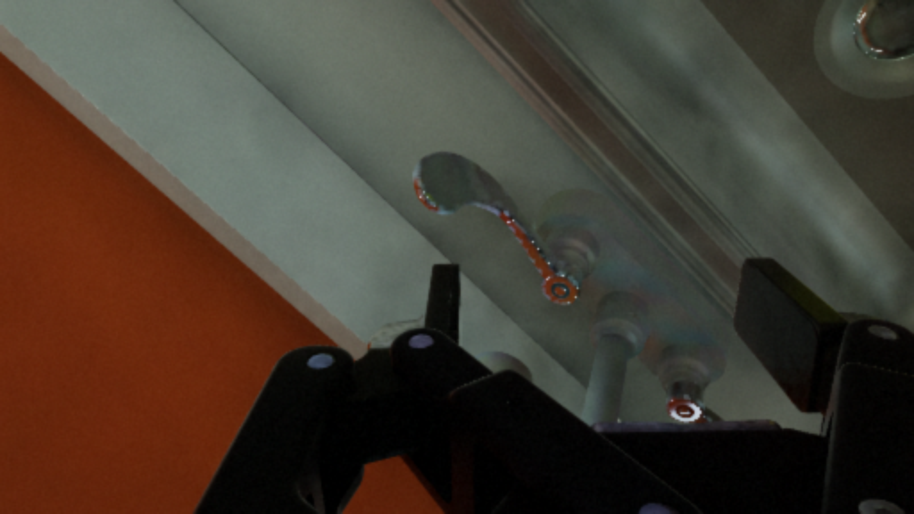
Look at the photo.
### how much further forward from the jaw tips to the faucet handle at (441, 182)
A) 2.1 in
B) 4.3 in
B

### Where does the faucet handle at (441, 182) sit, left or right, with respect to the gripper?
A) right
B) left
B

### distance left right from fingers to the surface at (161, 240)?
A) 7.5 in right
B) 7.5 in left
B

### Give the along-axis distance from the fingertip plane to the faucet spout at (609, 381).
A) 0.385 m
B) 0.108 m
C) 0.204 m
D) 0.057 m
B

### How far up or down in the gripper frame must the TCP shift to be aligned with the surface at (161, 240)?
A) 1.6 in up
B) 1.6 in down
B

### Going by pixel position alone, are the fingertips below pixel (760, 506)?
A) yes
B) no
B

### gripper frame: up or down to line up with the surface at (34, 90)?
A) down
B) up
B

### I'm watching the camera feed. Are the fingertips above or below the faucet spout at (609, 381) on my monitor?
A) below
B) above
B

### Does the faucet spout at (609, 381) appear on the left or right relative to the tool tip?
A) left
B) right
B

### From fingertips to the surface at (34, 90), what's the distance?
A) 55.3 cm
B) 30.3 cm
B

